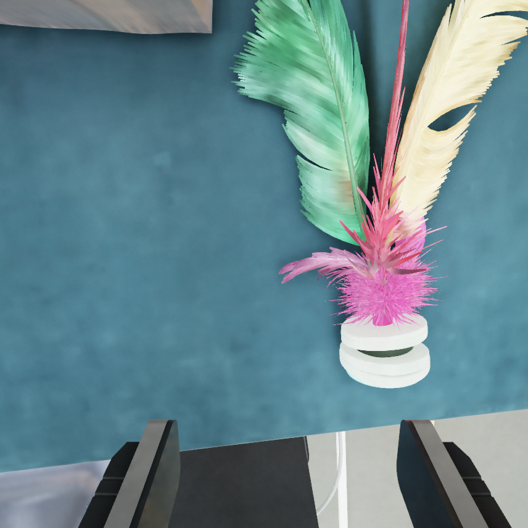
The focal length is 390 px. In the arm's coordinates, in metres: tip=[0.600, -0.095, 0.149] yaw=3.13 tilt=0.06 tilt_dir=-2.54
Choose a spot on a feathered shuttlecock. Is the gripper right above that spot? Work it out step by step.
Feathered shuttlecock: pixel (464, 61)
Where the gripper would land: (272, 308)
Error right in the picture ≈ 0.074 m
Error up in the picture ≈ 0.113 m
Picture right, in the arm's axes = (cos(yaw), sin(yaw)) = (cos(3.13), sin(3.13)) = (-1.000, 0.012)
Picture up, in the arm's axes = (-sin(yaw), cos(yaw)) = (-0.012, -1.000)
Move = error right × picture right + error up × picture up = 0.074 × (-1.000, 0.012) + 0.113 × (-0.012, -1.000) = (-0.075, -0.112) m
Goal = tip + move = (0.600, -0.095) + (-0.075, -0.112) = (0.525, -0.207) m
Length of the move = √((-0.075)² + (-0.112)²) = 0.135 m
Lined up (within 0.02 m)? 0.135 ≥ 0.02, so no
